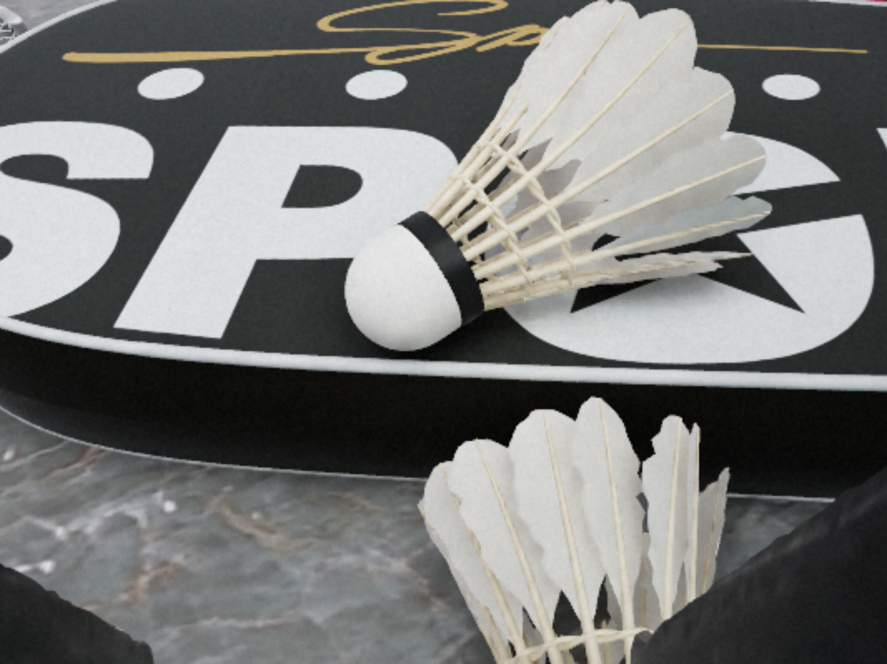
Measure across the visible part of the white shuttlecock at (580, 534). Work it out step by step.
True size: about 5.2 cm
Edges: (464, 597), (698, 472)
Size in the image = sqrt((698 - 464)^2 + (597 - 472)^2) = 265 px
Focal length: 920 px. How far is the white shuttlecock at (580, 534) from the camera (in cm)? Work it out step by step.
Distance from the camera = focal length * true size / size in the image = 920 * 5.2 / 265 = 18.1 cm
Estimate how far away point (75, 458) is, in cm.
25.1
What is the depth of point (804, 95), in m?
0.276
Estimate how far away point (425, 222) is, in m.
0.193
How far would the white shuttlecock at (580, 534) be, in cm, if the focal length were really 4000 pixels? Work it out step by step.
Distance from the camera = focal length * true size / size in the image = 4000 * 5.2 / 265 = 78.5 cm
